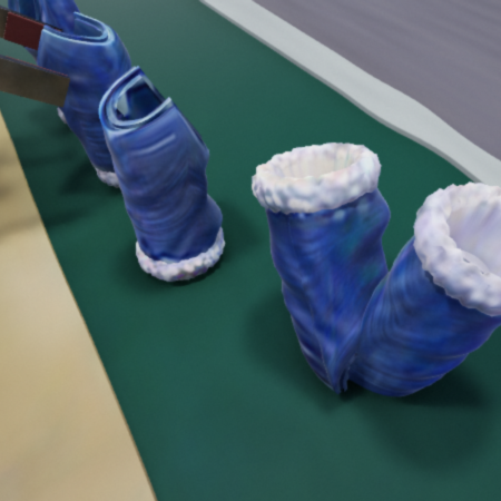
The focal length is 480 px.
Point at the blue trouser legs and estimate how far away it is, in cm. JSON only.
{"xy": [344, 215], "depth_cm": 25.2}
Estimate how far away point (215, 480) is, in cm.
28.6
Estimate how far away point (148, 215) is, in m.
0.351
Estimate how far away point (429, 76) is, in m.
0.599
